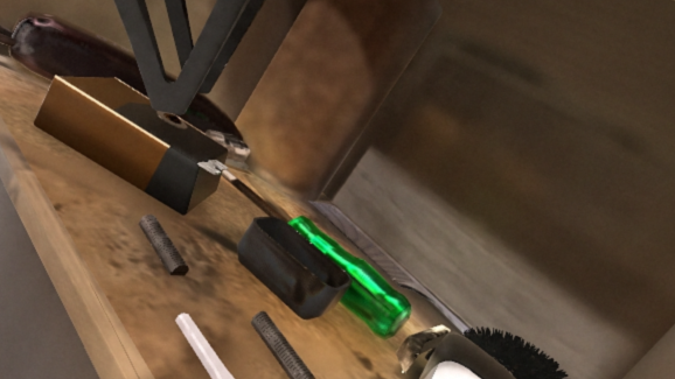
range the spot at <65, 134> to the black holder @ <311, 276>:
14.4cm
the spot at <283, 254> range from camera:
21.5cm
the spot at <357, 292> camera depth:
23.7cm
